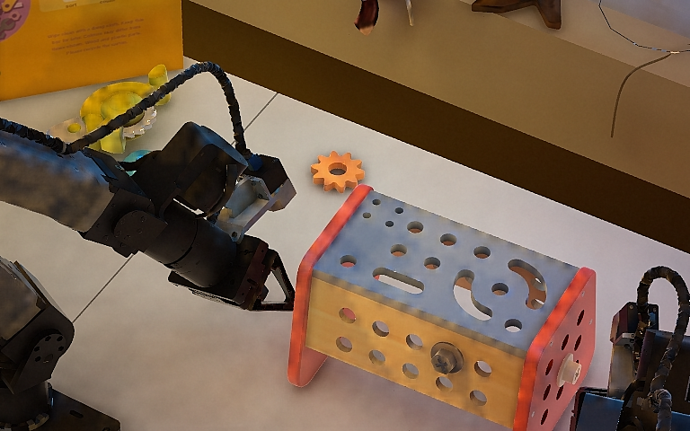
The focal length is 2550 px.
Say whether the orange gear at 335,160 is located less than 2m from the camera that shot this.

nope

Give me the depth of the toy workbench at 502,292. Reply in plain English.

2.44m from the camera.

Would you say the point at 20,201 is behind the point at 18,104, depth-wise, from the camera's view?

nope

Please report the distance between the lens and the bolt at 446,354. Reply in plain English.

Estimated at 2.32m.

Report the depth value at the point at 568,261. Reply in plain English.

It's about 2.58m away.

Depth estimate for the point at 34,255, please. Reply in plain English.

Maybe 2.58m.

